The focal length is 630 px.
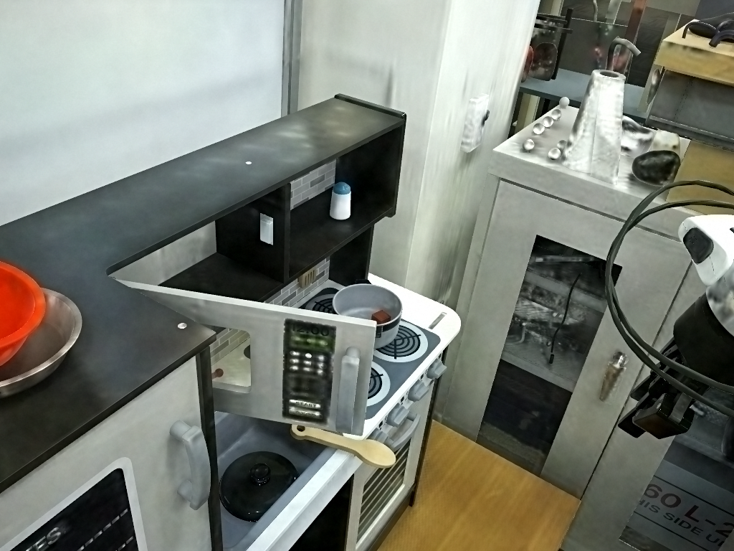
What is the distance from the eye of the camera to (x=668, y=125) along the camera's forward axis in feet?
3.836

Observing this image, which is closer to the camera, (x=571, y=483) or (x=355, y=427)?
(x=355, y=427)

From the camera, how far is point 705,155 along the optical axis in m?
1.151

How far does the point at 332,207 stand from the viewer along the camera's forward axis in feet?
3.386

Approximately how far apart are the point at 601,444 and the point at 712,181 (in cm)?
69.9

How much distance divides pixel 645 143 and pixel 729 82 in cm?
28.4

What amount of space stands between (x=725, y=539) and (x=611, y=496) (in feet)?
0.840

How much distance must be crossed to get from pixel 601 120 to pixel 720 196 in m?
0.262

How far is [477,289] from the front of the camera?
154.0cm

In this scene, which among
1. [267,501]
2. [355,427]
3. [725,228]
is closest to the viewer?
[725,228]

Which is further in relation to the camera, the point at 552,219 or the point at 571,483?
the point at 571,483

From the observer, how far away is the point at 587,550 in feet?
5.594

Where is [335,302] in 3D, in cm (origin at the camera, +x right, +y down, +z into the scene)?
(-5.7, 4.8, 111.4)

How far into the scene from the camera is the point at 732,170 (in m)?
1.136

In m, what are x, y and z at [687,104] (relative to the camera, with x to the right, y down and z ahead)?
(0.583, -0.311, 1.137)

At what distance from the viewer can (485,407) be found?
169.0 cm

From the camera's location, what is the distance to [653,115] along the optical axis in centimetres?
117.6
